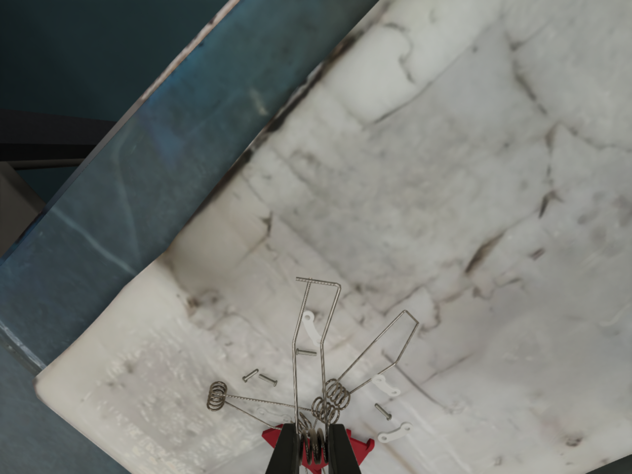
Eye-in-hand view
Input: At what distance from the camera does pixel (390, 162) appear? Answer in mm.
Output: approx. 118 mm
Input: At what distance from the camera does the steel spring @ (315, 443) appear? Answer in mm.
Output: approx. 90 mm
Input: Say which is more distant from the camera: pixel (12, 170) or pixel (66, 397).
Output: pixel (12, 170)
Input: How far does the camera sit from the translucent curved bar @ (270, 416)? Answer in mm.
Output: approx. 163 mm
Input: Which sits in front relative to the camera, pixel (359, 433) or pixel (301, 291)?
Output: pixel (301, 291)
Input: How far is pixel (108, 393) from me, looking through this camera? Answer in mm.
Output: approx. 179 mm
